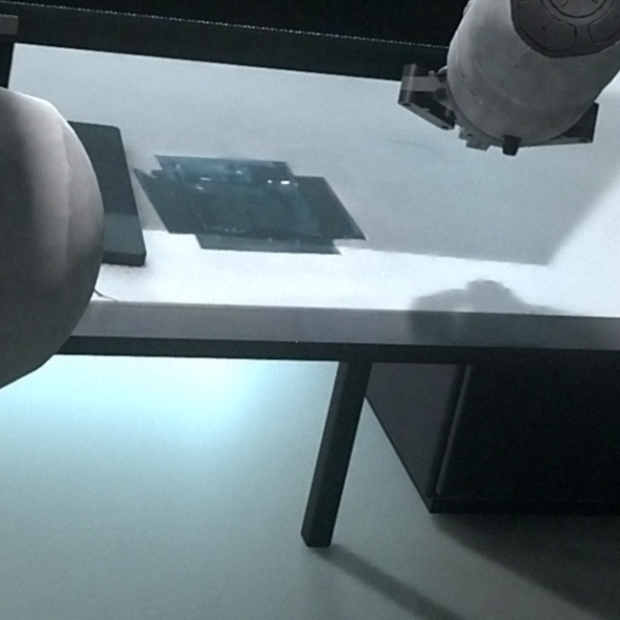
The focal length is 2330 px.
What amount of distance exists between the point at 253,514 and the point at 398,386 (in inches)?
10.46

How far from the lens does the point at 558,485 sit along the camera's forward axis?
2.79 m

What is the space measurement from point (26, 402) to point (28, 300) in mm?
2120

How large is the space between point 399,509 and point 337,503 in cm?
15.8

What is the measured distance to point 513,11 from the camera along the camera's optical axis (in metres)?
1.18

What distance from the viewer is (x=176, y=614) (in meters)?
2.51

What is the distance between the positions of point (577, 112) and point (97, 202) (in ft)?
1.86

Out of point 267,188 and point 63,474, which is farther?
point 63,474

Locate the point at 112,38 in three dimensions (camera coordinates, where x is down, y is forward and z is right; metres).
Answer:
(-0.172, 1.477, -0.125)

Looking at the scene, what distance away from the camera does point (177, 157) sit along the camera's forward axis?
1.73 meters

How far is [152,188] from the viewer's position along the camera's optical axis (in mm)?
1667

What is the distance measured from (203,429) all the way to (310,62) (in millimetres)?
1408

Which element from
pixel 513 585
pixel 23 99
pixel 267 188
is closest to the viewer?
pixel 23 99

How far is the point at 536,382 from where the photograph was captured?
2708 millimetres

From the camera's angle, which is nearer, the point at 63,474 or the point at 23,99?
the point at 23,99

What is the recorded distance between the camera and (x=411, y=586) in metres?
2.65

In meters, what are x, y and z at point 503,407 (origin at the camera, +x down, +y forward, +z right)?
(0.114, 2.713, 0.225)

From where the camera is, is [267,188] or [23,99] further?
[267,188]

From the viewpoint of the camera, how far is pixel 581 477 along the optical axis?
2.79 metres

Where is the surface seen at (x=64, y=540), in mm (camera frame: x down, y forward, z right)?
(257, 2599, -273)

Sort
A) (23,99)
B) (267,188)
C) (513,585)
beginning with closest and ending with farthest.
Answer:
(23,99), (267,188), (513,585)

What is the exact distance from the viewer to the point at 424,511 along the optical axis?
2806 millimetres

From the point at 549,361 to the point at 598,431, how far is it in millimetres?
1107
